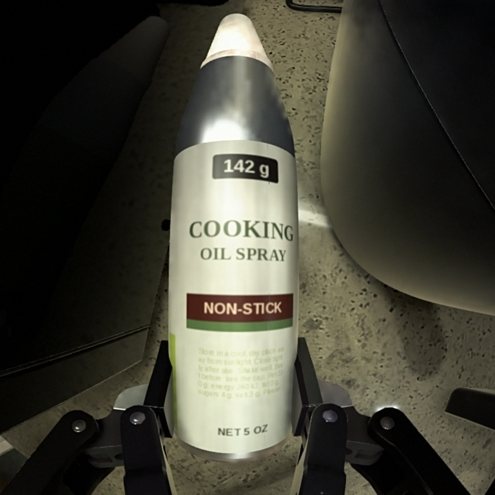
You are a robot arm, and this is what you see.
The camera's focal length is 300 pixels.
Input: Does the cooking spray can near <236, 108> have a width larger than 80 millimeters? (Y/N)
Output: N
